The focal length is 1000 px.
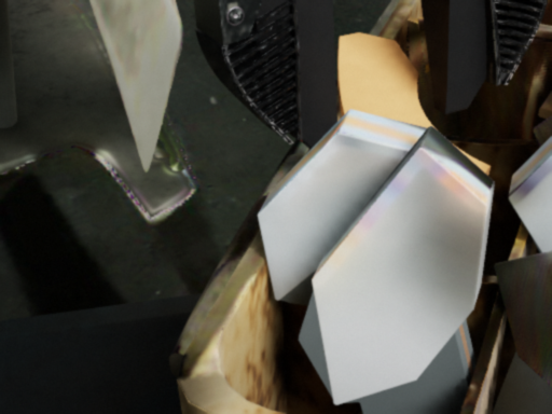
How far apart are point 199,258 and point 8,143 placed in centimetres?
31.1

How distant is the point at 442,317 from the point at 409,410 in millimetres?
39

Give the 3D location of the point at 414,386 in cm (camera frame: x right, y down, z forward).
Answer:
(4.0, 5.2, 29.2)

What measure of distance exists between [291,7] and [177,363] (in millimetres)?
114

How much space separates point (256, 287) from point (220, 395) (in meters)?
0.046

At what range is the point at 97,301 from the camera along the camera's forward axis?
962mm

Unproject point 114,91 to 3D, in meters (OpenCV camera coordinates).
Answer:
(-0.199, -0.143, 1.242)

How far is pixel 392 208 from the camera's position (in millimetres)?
261

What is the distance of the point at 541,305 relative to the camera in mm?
276

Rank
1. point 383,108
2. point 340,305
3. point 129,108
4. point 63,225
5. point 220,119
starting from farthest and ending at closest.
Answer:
1. point 220,119
2. point 63,225
3. point 129,108
4. point 383,108
5. point 340,305

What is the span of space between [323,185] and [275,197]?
17 millimetres

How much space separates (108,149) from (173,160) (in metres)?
0.080

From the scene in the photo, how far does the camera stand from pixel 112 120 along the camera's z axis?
3.918 feet

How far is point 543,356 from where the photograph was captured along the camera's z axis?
0.911 feet

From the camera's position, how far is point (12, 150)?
115.5 centimetres

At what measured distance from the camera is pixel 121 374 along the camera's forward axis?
0.547 m

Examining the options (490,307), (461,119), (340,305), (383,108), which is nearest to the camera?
(340,305)

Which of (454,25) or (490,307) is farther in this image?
(454,25)

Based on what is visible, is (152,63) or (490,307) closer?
(490,307)

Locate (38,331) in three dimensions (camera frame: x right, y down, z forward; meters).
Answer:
(-0.136, 0.071, 0.575)

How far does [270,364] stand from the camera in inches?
13.31

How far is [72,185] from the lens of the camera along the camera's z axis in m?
1.100

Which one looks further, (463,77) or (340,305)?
(463,77)
